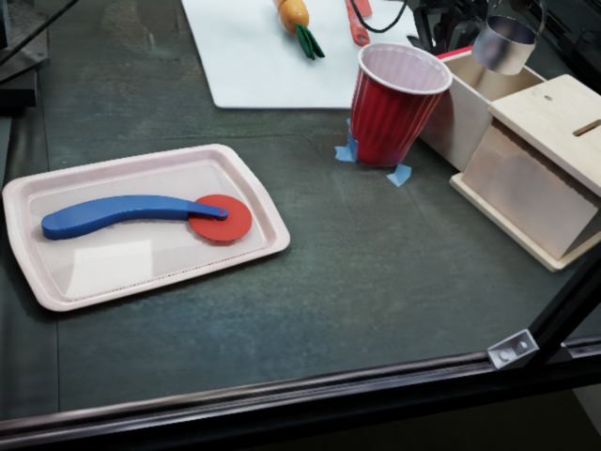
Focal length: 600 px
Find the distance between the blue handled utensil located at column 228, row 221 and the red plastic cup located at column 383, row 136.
190 mm
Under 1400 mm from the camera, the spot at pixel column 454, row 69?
Yep
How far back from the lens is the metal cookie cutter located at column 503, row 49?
586 mm
